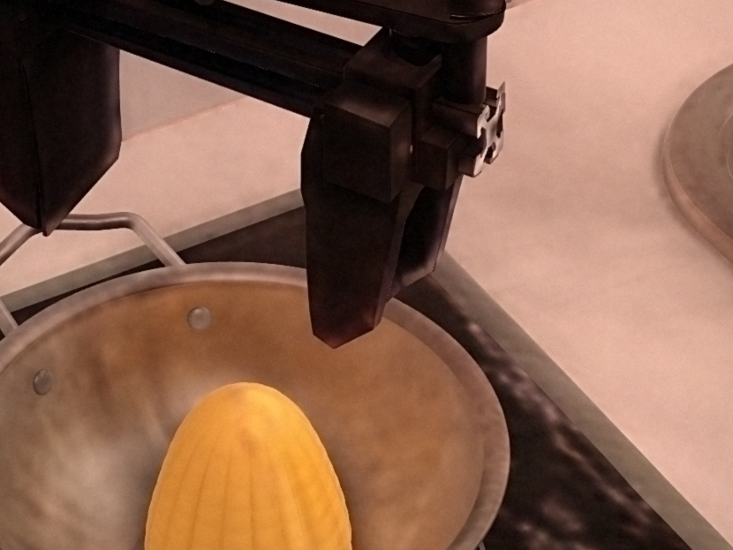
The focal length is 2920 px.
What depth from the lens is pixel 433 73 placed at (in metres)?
0.423

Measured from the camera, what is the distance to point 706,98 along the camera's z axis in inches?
24.80

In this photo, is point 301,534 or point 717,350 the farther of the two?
point 717,350

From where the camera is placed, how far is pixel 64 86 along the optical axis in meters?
0.469

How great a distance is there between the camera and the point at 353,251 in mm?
442

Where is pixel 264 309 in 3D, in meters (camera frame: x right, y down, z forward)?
(-0.019, 0.006, 0.539)

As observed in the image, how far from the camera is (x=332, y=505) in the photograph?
1.668 feet

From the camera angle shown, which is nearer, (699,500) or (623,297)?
(699,500)

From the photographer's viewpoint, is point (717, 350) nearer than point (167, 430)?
No

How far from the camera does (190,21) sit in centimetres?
44.2

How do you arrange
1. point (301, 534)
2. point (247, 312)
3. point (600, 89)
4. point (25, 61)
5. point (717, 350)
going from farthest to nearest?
point (600, 89) > point (717, 350) > point (247, 312) > point (301, 534) > point (25, 61)

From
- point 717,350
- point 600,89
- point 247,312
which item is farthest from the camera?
point 600,89

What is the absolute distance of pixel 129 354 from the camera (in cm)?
53.8

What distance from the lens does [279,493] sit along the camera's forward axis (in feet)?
1.632

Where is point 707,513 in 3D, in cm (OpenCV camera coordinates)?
(6.3, 4.4, 54.1)

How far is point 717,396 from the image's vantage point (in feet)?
1.855

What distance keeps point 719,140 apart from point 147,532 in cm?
17.1

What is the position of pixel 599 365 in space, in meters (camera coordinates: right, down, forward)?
(0.046, 0.018, 0.572)

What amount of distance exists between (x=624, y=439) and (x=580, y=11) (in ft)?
0.480

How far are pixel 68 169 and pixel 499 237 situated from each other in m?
0.145

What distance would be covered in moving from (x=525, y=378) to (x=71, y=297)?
9.2cm

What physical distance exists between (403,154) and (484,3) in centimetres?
2.6

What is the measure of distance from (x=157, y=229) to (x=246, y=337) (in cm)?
6.8
